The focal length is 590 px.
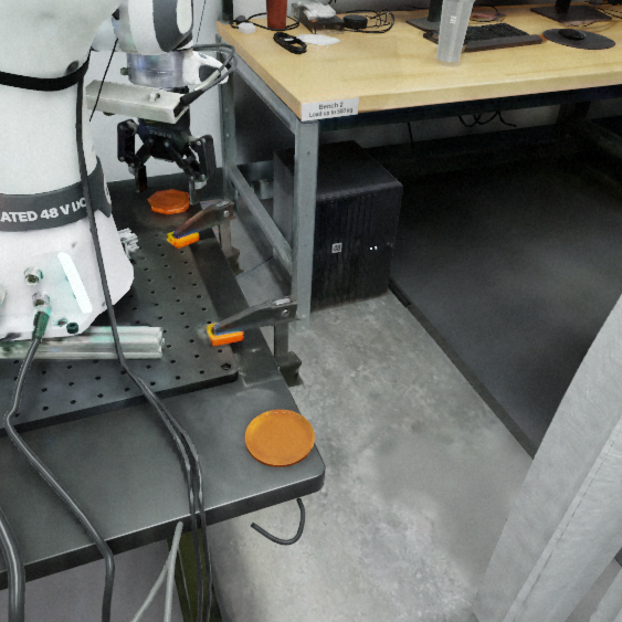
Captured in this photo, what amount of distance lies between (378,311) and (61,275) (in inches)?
62.44

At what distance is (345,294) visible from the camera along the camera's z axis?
2069 millimetres

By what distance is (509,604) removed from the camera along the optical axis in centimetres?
97.0

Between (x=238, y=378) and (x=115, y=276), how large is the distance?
0.173 meters

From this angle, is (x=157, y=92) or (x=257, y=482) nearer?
(x=257, y=482)

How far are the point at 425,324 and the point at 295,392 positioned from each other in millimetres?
549

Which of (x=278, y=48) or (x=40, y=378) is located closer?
(x=40, y=378)

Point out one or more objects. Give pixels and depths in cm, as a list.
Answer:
- keyboard (475, 31): 210.7 cm
- translucent grey bottle (453, 2): 175.2 cm

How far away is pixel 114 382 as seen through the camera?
1.977 ft

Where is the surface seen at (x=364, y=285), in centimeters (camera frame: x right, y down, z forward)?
(18.5, -8.9, 207.3)

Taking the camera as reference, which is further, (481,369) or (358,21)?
(358,21)

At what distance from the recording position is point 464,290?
7.277 ft

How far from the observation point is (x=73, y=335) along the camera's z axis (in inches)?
23.84

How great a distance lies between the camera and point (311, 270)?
1.845 meters

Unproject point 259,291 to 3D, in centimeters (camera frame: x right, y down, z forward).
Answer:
(-18.8, -7.2, 215.8)

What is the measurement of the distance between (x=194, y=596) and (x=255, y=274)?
52.76 inches

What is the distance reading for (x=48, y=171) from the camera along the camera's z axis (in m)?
0.537

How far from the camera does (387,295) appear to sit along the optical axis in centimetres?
217.1
